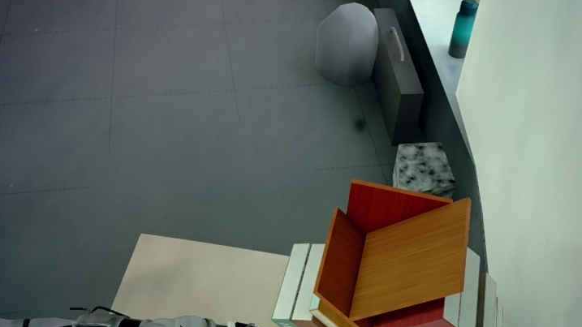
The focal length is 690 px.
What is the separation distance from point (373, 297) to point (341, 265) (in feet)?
0.249

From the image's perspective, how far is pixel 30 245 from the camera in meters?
2.692

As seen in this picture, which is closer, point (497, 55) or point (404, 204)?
point (404, 204)

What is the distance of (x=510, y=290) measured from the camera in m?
1.941

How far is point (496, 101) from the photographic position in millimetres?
2349

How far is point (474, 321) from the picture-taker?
1062 millimetres

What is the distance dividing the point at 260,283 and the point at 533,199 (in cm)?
74.8

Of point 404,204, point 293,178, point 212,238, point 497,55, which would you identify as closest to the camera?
point 404,204

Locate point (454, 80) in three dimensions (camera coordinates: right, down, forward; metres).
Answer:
(0.695, -0.351, 2.935)

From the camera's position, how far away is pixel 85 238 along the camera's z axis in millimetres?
2729

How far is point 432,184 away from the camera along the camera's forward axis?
9.104ft

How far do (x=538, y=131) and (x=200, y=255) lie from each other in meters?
0.947

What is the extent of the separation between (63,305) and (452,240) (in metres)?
1.862

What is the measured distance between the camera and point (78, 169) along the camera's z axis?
2996 millimetres

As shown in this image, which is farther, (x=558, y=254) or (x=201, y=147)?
(x=201, y=147)

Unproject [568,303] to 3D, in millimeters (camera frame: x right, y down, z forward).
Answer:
(591, 297, 1478)

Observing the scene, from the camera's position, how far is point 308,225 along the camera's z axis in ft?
9.259
